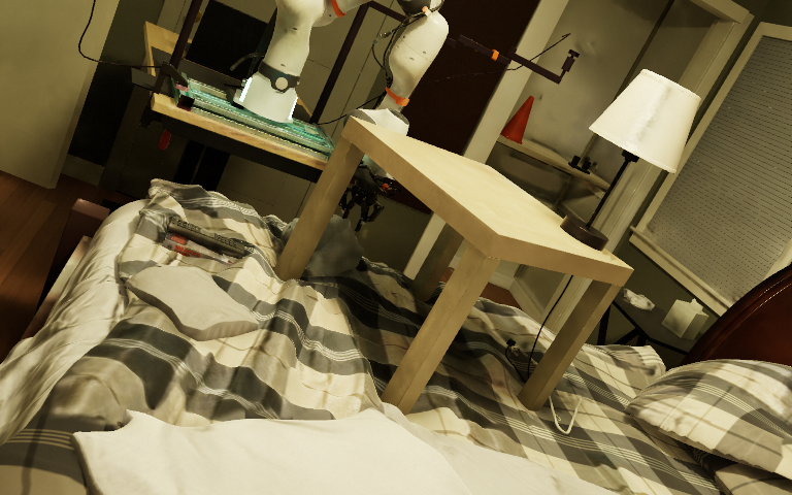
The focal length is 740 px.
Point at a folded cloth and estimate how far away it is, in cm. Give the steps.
Position in the image: (188, 314)
Opposite edges: (150, 267), (235, 336)
Span in pixels = sqrt((235 - 150)^2 + (336 - 267)^2) = 109 px
Real span ≈ 21.0 cm
Distance = focal length * real span / span in pixels = 740 * 21.0 / 109 = 142.6 cm
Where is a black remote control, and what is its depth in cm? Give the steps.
Position in the image: (207, 241)
Opposite edges: (168, 223), (244, 253)
Span in pixels = sqrt((244 - 168)^2 + (253 - 223)^2) = 82 px
Real span ≈ 18.1 cm
Distance = focal length * real span / span in pixels = 740 * 18.1 / 82 = 163.3 cm
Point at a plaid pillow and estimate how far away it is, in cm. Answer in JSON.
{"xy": [745, 395], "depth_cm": 207.1}
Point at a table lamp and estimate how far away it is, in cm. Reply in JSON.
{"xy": [635, 128], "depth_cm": 163.4}
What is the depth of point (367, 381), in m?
1.47
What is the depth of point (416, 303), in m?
2.08
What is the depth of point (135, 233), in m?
1.66
